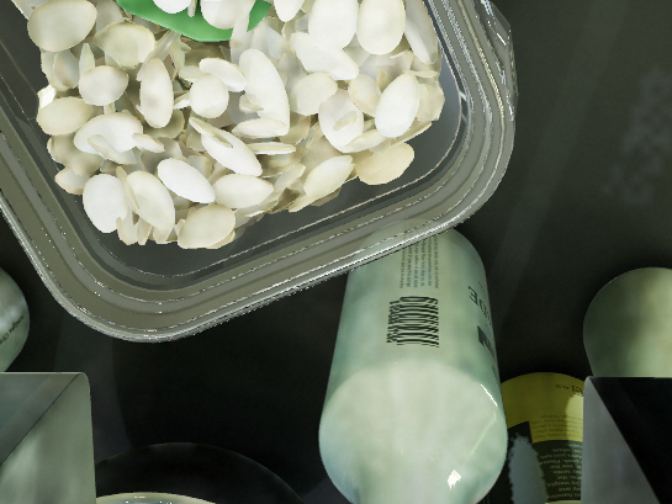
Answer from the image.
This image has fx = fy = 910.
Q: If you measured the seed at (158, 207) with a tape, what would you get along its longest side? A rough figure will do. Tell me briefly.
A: The object referred to as the seed at (158, 207) is roughly 2 centimeters long.
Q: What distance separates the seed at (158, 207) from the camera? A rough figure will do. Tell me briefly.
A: Along the camera's viewing axis, the seed at (158, 207) is 26 centimeters out.
